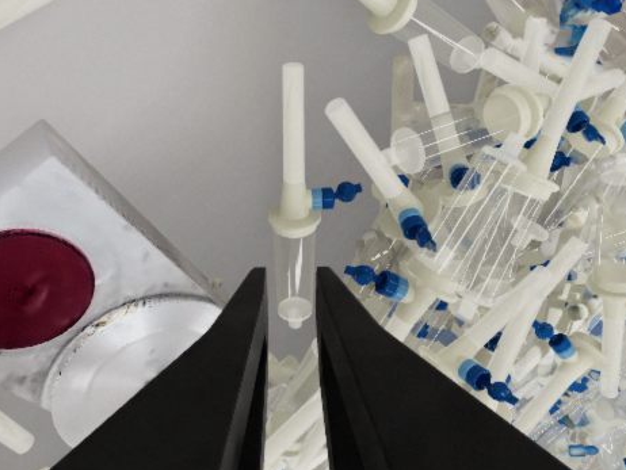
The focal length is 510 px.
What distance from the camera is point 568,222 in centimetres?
20.6

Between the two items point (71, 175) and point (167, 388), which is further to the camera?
point (71, 175)

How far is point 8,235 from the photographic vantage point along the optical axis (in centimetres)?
10.5

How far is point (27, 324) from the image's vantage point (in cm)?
11.6

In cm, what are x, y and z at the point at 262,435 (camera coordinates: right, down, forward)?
(-1.0, 3.8, 9.9)

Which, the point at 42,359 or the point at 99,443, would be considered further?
the point at 42,359

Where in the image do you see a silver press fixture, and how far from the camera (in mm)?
(80, 331), 127 mm

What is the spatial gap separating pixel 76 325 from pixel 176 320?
0.079ft

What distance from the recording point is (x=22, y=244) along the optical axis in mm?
108

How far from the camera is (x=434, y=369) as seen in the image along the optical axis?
0.07 meters

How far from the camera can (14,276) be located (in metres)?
0.11

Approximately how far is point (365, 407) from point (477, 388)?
110 millimetres

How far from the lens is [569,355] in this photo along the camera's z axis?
202 millimetres

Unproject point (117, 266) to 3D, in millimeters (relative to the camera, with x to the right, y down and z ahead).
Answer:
(-48, 7, 123)

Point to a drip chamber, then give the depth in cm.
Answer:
[297,202], 16.6 cm

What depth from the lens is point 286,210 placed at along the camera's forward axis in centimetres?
16.7

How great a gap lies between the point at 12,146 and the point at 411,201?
109 mm

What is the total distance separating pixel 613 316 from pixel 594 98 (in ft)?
0.26

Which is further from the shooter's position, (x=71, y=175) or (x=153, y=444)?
(x=71, y=175)
